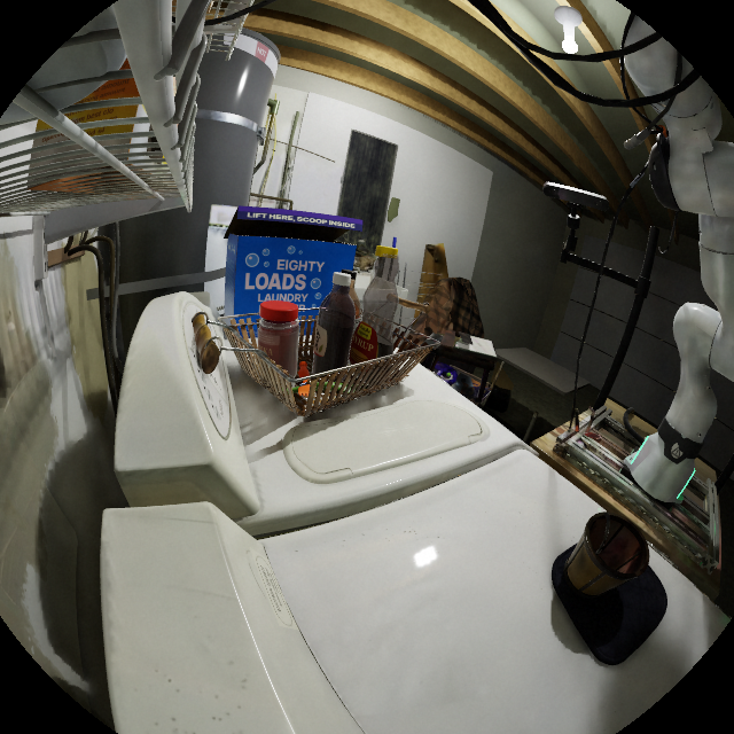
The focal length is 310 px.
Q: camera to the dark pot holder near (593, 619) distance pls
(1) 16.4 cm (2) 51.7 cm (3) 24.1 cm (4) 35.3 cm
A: (1) 16.4 cm
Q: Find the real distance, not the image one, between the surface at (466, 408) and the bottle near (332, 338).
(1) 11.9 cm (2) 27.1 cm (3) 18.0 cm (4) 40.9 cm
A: (2) 27.1 cm
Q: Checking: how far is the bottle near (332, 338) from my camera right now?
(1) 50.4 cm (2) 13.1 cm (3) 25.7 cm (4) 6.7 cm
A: (1) 50.4 cm
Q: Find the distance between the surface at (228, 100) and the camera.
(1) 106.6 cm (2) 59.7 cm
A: (2) 59.7 cm
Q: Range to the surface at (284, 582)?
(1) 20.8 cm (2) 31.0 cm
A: (1) 20.8 cm
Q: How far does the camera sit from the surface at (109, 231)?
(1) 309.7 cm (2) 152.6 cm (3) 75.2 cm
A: (3) 75.2 cm
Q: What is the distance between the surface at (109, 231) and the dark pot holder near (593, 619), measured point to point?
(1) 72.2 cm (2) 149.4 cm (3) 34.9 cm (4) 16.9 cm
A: (2) 149.4 cm
